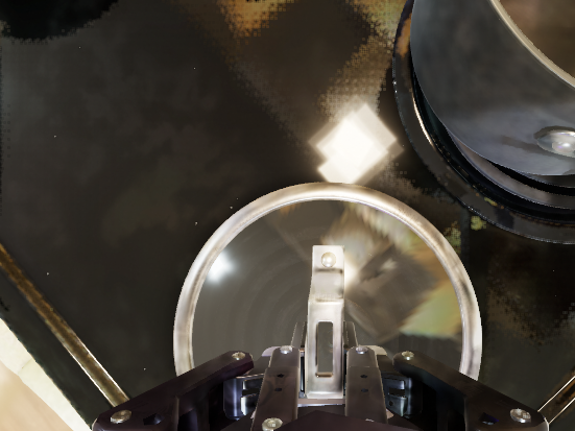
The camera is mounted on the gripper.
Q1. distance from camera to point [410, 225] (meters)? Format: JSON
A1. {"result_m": 0.223}

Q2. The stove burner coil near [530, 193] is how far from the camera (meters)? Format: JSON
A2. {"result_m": 0.229}

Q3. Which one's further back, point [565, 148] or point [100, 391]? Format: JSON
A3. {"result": "point [100, 391]"}

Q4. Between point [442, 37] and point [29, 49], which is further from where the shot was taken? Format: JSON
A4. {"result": "point [29, 49]"}

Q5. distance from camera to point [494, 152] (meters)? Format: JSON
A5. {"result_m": 0.209}

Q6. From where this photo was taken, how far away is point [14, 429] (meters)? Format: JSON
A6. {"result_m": 1.221}

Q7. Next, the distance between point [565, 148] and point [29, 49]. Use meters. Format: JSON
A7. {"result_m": 0.333}

